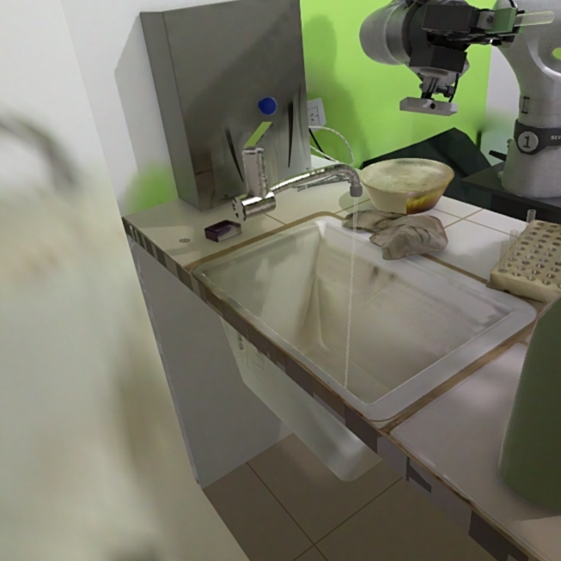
### Tell me whether the cloth towel at (420, 230) is closer to the camera than the cream round container at (380, 182).
yes

### What's the camera depth reading for the translucent tube at (525, 17)? [cm]
54.2 cm

### Who is nearer to the camera, the chrome tap at (246, 209) or the spot at (190, 80)?
the chrome tap at (246, 209)

